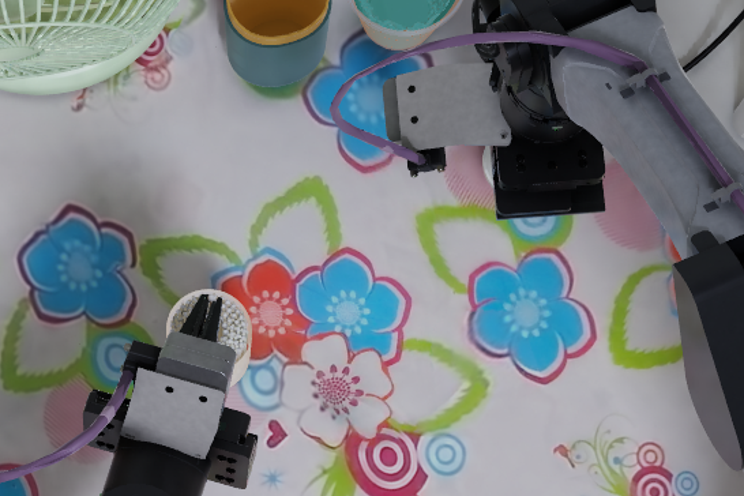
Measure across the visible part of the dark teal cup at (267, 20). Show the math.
Actual size ~ 6.7 cm
Endpoints: (224, 20), (329, 20)
Apparent size = 329 - 224 = 105 px
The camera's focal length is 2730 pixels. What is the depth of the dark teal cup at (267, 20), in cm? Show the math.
Distance from the camera = focal length * actual size / apparent size = 2730 * 6.7 / 105 = 174.2 cm
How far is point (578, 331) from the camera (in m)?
1.786
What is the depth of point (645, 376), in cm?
177.8
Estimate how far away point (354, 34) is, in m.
1.834
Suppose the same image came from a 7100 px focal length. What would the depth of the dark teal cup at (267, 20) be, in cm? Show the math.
Distance from the camera = focal length * actual size / apparent size = 7100 * 6.7 / 105 = 453.0 cm
